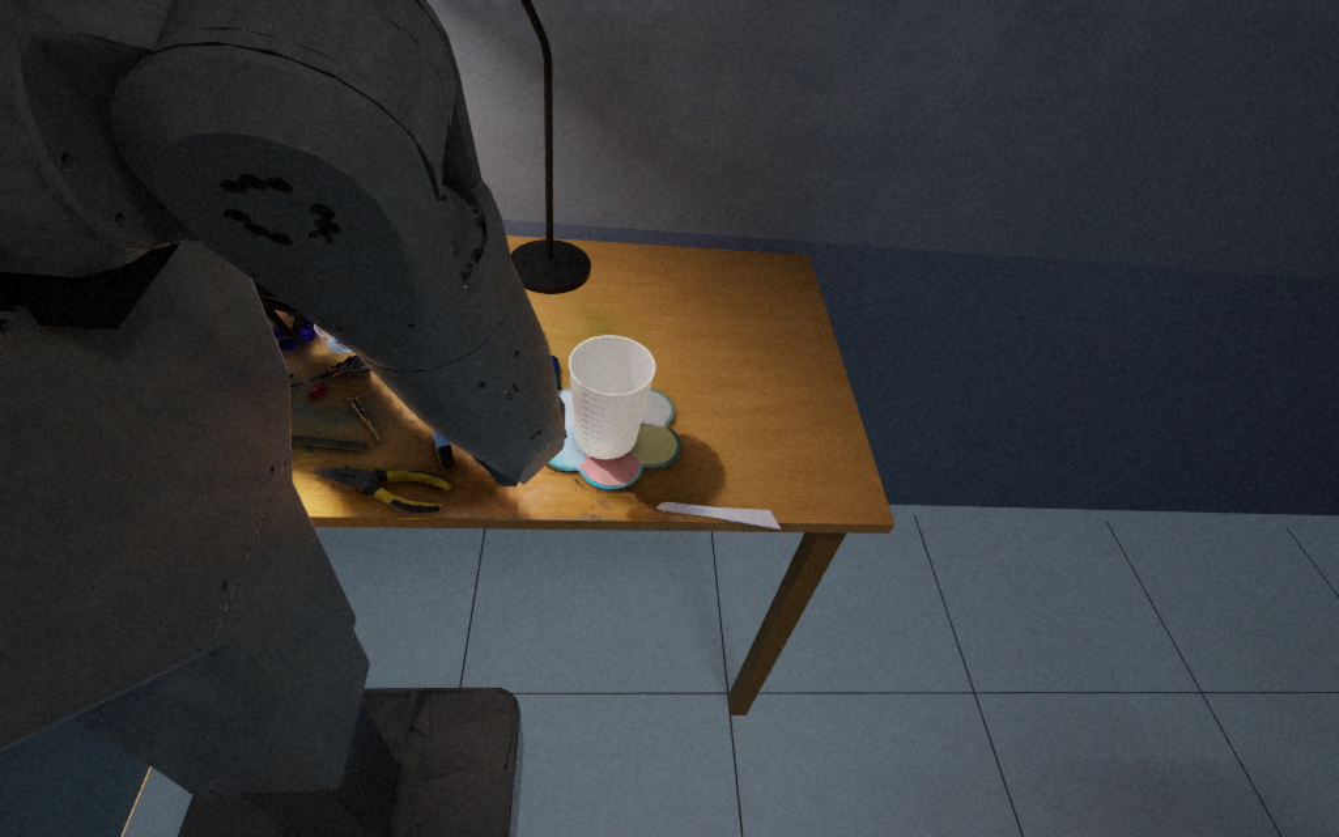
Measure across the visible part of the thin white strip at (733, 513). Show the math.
Real size ~ 14.7 cm
Edge pixels: (661, 502), (775, 520)
Size in the image = sqrt((775 - 661)**2 + (520 - 502)**2) = 115 px
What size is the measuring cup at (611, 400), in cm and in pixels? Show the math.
Real size ~ 16.2 cm
Edge pixels: (611, 334), (611, 459)
Size in the image = 459 - 334 = 125 px
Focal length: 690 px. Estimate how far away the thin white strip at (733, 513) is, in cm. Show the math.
Distance from the camera = focal length * real size / size in the image = 690 * 14.7 / 115 = 88.2 cm
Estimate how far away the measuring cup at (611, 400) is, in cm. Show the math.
Distance from the camera = focal length * real size / size in the image = 690 * 16.2 / 125 = 89.4 cm
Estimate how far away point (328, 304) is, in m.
0.344
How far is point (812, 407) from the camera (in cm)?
104.0
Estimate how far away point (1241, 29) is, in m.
1.066
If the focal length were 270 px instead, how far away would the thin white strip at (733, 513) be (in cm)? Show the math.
Distance from the camera = focal length * real size / size in the image = 270 * 14.7 / 115 = 34.5 cm
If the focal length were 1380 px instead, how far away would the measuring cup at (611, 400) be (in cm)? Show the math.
Distance from the camera = focal length * real size / size in the image = 1380 * 16.2 / 125 = 178.8 cm
